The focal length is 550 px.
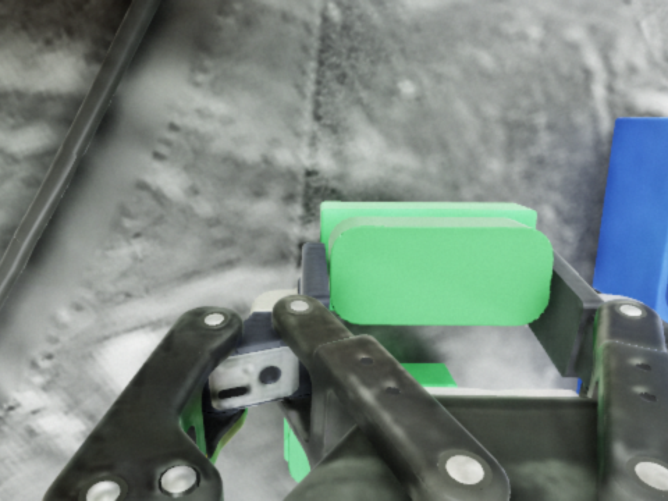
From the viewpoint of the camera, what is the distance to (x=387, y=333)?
215 mm

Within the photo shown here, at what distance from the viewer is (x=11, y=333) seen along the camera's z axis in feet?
0.679

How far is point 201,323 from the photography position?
11.5cm

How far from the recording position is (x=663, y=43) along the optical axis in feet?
0.644

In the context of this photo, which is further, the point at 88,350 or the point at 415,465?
the point at 88,350

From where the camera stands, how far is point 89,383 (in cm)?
21.3

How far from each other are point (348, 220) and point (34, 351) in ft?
0.459

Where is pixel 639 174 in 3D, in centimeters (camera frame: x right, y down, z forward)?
(9.9, -2.5, 18.6)

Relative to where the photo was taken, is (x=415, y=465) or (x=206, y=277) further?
(x=206, y=277)

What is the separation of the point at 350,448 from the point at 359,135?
0.132 m

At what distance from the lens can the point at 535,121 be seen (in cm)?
20.0

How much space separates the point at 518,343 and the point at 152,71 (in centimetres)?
16.9

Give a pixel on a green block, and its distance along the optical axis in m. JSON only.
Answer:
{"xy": [391, 240], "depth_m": 0.146}

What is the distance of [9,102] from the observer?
188mm

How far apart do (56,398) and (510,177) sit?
0.194 m

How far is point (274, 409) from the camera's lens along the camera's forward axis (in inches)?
8.67

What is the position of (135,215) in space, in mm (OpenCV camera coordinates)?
(-73, -13, 199)

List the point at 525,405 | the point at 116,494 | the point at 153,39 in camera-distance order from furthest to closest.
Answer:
1. the point at 153,39
2. the point at 525,405
3. the point at 116,494
